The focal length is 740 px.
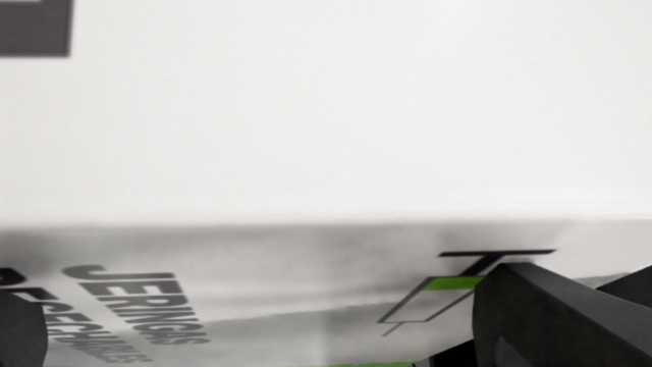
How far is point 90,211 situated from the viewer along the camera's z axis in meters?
0.071

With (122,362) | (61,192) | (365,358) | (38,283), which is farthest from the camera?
(365,358)

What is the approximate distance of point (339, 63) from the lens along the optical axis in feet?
0.258

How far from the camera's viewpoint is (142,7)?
0.079 meters

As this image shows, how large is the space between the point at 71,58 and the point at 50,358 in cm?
13.4

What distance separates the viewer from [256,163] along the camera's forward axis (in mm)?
74

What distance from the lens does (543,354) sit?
8.0 cm

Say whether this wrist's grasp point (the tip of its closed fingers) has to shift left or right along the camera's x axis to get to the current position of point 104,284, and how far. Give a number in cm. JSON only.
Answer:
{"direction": "left", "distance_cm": 2.0}

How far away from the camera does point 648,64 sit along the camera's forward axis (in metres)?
0.082

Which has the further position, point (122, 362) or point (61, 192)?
point (122, 362)

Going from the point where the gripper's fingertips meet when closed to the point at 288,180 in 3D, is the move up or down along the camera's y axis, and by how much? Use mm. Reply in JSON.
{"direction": "up", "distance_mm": 18}

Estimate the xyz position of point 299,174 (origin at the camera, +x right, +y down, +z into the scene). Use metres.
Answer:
(-0.003, -0.001, 0.074)

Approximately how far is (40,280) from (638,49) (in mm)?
78

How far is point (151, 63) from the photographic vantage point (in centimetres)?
7.7

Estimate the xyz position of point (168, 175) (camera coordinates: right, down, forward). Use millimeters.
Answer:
(-16, -1, 73)

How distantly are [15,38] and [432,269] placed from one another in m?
0.058

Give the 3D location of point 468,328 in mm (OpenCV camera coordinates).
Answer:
(32, 33, 167)

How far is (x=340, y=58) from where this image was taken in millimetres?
79

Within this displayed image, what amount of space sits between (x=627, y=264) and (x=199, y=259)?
0.193 ft

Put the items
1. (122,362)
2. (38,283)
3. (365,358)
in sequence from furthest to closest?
(365,358) > (122,362) > (38,283)

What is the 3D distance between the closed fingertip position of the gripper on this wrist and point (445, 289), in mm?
29

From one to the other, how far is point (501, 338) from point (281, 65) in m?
0.049

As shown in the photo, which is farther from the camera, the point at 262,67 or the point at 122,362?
the point at 122,362

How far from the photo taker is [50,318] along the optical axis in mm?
126

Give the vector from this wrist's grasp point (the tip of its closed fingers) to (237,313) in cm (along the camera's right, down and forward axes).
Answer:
(-0.5, 0.6, 1.6)

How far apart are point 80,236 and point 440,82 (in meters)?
0.041

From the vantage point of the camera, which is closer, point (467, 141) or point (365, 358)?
point (467, 141)
